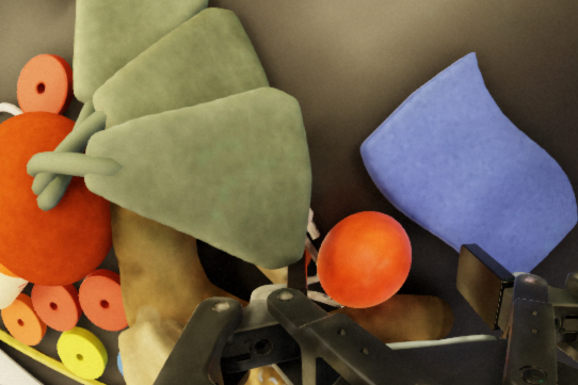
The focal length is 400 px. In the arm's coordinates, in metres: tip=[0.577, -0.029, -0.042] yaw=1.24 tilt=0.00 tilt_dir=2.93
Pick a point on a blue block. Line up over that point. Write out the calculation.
Blue block: at (472, 174)
Where the gripper would land: (371, 236)
Offset right in the image ~ 0.046 m
Offset up in the image ~ 0.034 m
Image right, in the arm's axes = (cos(yaw), sin(yaw)) = (cos(1.24), sin(1.24)) = (0.325, 0.946)
Image up, in the arm's axes = (-sin(yaw), cos(yaw)) = (-0.946, 0.325)
Move = offset right * image right + offset up * image up = 0.046 * (0.325, 0.946) + 0.034 * (-0.946, 0.325) = (-0.017, 0.055) m
Target = tip + move = (0.577, -0.029) + (-0.017, 0.055) = (0.560, 0.026) m
Length of the move = sqrt((-0.017)**2 + 0.055**2) = 0.058 m
Lined up before the move (within 0.02 m)? 0.058 >= 0.02, so no
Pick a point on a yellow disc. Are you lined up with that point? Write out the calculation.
Yellow disc: at (79, 345)
Where the gripper would land: (371, 236)
Offset right in the image ~ -0.176 m
Offset up in the image ~ -0.068 m
Image right, in the arm's axes = (cos(yaw), sin(yaw)) = (cos(1.24), sin(1.24)) = (0.325, 0.946)
Image up, in the arm's axes = (-sin(yaw), cos(yaw)) = (-0.946, 0.325)
Move = offset right * image right + offset up * image up = -0.176 * (0.325, 0.946) + (-0.068) * (-0.946, 0.325) = (0.007, -0.189) m
Target = tip + move = (0.577, -0.029) + (0.007, -0.189) = (0.584, -0.218) m
Length of the move = sqrt(0.007**2 + (-0.189)**2) = 0.189 m
Lined up (within 0.02 m)? 0.189 >= 0.02, so no
